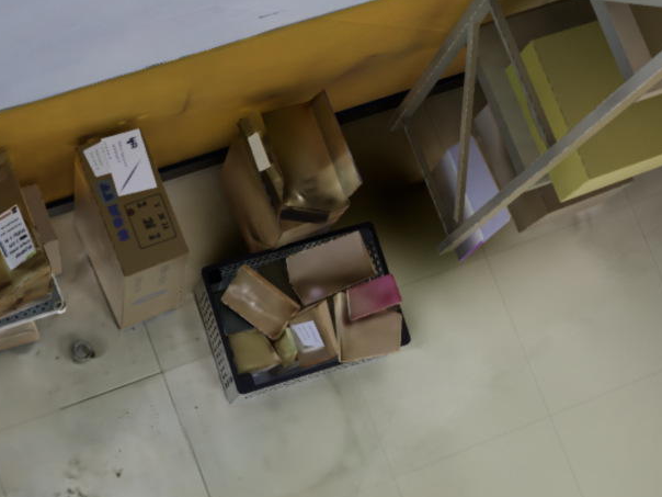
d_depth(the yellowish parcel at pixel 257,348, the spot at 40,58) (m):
0.89
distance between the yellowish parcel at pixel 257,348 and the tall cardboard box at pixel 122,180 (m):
0.63
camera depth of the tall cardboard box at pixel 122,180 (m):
3.02
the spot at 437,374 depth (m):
3.75
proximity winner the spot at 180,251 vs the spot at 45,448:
spot at 180,251
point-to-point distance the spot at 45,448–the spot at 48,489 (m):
0.11
